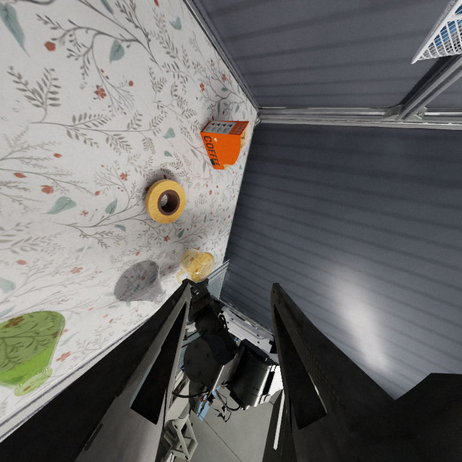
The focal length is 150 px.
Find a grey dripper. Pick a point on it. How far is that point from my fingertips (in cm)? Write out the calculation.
Where the fingertips would meet: pixel (230, 291), depth ~ 10.0 cm
Grey dripper: pixel (139, 283), depth ~ 33.0 cm
Forward = object depth - fingertip depth = 33.0 - 10.0 = 23.0 cm
Right of the fingertips ~ -20.5 cm
Down from the fingertips ~ 7.8 cm
Straight-line distance = sqrt(forward**2 + right**2 + down**2) = sqrt(23.0**2 + (-20.5)**2 + 7.8**2) = 31.8 cm
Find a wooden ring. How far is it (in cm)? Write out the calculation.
Position in the image: (172, 207)
Opposite edges: (158, 221), (172, 180)
Apparent size = sqrt((172 - 158)**2 + (221 - 180)**2) = 43 px
Actual size ~ 9.7 cm
Depth = focal length * actual size / apparent size = 150 * 9.7 / 43 = 33.8 cm
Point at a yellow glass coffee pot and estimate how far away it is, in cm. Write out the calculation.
Position in the image: (193, 257)
Opposite edges: (179, 263), (211, 271)
Apparent size = sqrt((211 - 179)**2 + (271 - 263)**2) = 33 px
Actual size ~ 10.9 cm
Depth = focal length * actual size / apparent size = 150 * 10.9 / 33 = 49.5 cm
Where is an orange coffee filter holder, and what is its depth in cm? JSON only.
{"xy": [218, 139], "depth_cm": 36.5}
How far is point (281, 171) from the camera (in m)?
0.649
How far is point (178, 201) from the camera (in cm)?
35.8
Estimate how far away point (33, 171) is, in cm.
18.2
